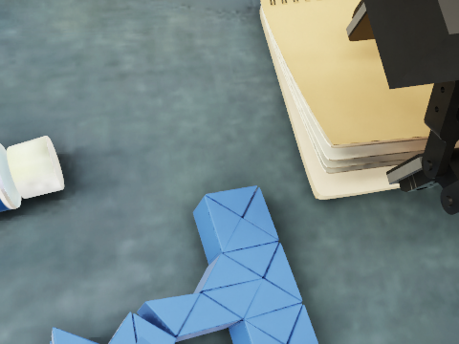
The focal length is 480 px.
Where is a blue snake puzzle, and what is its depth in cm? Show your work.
Location: (251, 268)
Endpoints: (213, 193), (213, 331)
Size in the image = 331 - 193 = 138 px
Real size ~ 6.9 cm
Distance from the camera = focal length * real size / size in the image = 480 * 6.9 / 138 = 24.0 cm
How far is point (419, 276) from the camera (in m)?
0.27
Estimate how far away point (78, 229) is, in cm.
26.4
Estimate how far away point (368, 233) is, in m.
0.28
